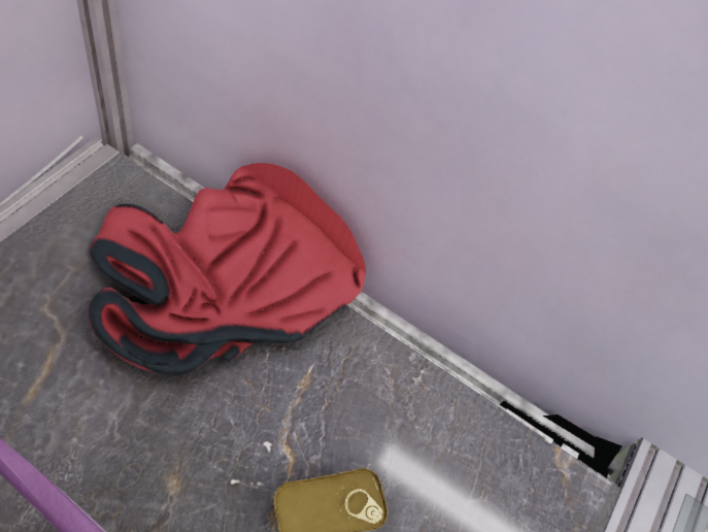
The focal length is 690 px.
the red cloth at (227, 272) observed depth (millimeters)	745
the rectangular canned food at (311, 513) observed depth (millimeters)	611
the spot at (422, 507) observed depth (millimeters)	679
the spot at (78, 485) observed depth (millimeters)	636
